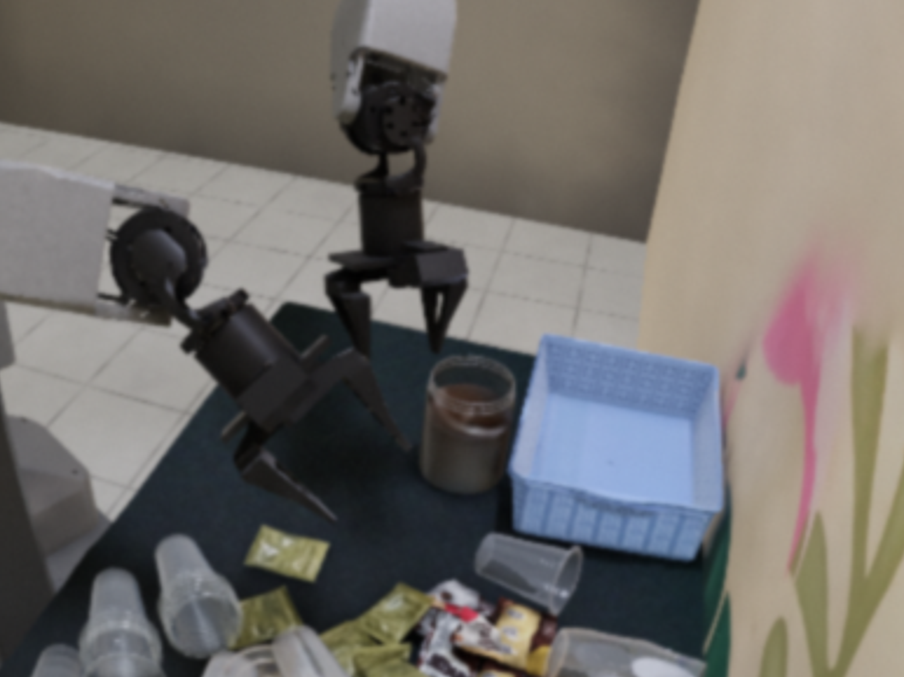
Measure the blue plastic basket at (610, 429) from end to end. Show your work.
Actual span ≈ 21.4 cm
Edges: (517, 429), (720, 468)
Span in the image = sqrt((720 - 517)^2 + (468 - 429)^2) = 207 px
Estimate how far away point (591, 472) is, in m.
0.931
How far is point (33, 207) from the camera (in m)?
0.507
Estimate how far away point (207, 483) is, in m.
0.839
